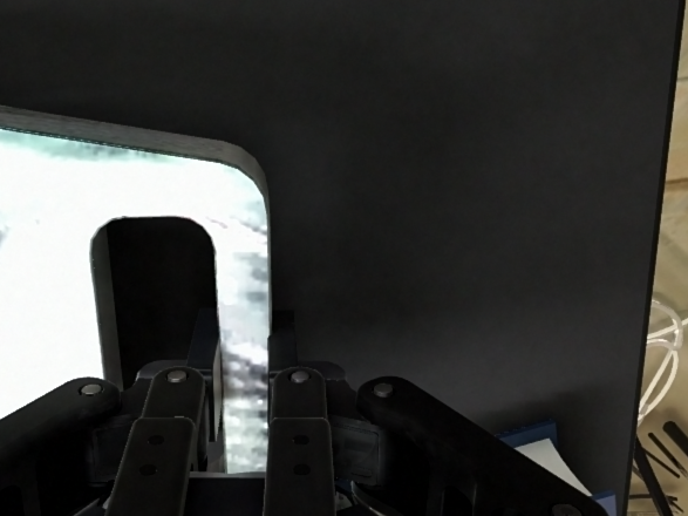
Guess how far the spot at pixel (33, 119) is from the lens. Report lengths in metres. 0.176
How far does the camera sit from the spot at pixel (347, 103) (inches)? 8.9
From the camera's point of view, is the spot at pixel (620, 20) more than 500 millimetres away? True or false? False.
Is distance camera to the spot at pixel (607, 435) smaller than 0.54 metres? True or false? True.
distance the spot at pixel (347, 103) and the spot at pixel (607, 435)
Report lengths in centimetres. 16.9
